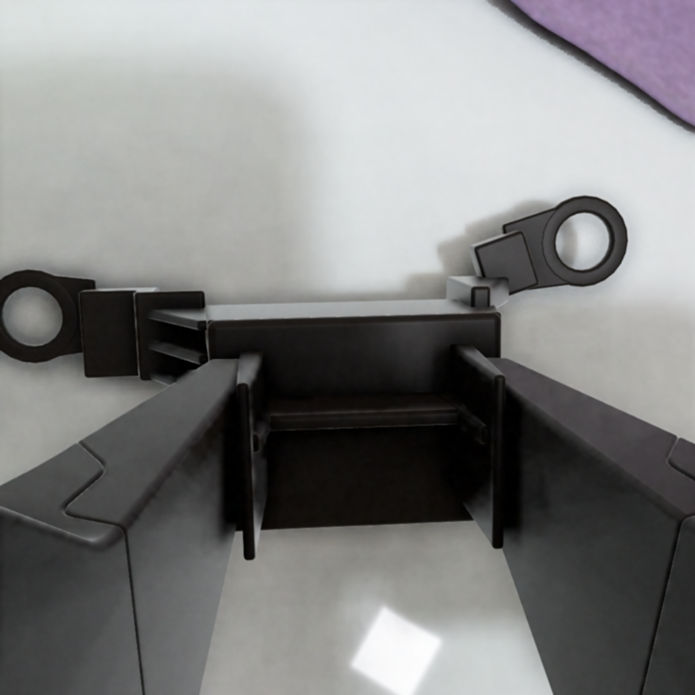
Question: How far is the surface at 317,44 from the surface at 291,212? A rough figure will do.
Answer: 3 cm

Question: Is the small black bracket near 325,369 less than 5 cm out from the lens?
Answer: No

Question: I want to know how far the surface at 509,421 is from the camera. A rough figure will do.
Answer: 9 cm

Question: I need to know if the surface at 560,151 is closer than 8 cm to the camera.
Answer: No

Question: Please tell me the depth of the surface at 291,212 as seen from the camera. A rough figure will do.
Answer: 15 cm

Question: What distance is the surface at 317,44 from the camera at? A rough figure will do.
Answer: 16 cm

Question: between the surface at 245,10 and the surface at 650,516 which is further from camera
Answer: The surface at 245,10

